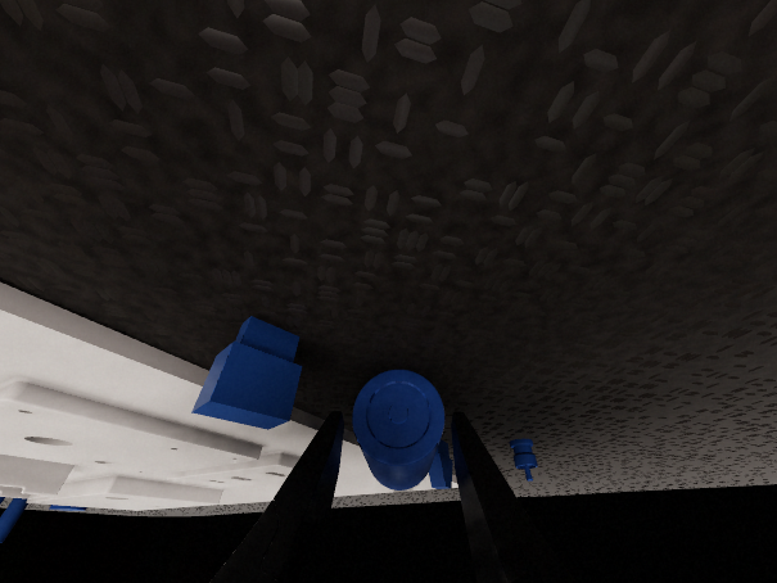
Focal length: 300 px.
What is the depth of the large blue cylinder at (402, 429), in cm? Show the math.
Actual span: about 3.1 cm
Edges: (352, 413), (439, 442)
Span in the image = sqrt((439 - 352)^2 + (442 - 413)^2) = 92 px
Distance from the camera = focal length * actual span / span in the image = 300 * 3.1 / 92 = 10.1 cm
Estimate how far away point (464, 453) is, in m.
0.10
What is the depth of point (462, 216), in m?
0.06
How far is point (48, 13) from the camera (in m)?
0.04
